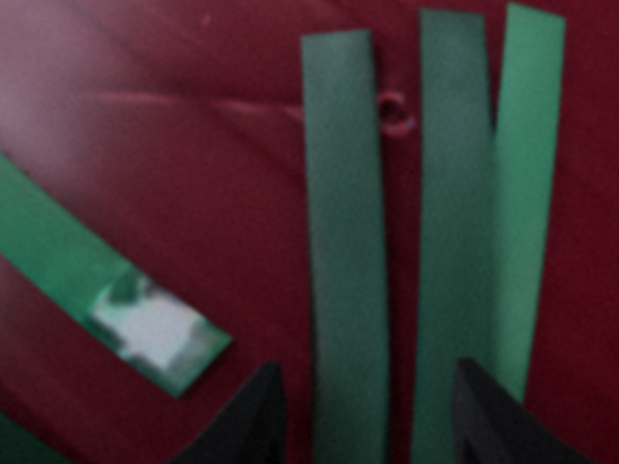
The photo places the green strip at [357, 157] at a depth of 122 mm.
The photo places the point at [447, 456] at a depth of 115 mm.
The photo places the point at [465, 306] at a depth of 119 mm.
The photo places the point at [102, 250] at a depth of 118 mm.
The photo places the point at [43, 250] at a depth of 118 mm.
